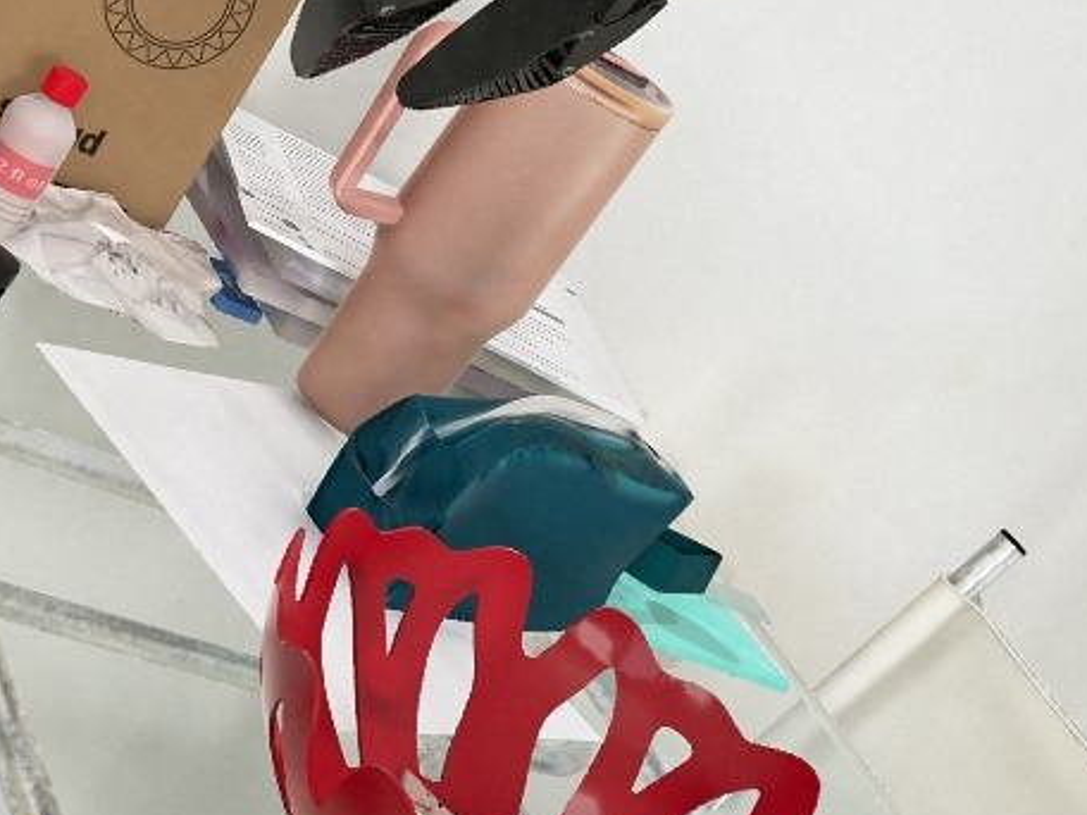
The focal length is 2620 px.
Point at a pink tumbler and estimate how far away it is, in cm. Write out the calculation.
Location: (561, 144)
Endpoints: (329, 176), (534, 302)
Size in pixels = √((534 − 329)² + (302 − 176)²) = 241 px
Real size ≈ 13.8 cm
Depth = focal length × real size ÷ size in pixels = 2620 × 13.8 ÷ 241 = 150.0 cm
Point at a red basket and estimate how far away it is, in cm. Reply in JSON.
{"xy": [494, 780], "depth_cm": 112.8}
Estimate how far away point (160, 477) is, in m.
1.320
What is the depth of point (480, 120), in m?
1.464
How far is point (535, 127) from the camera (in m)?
1.445
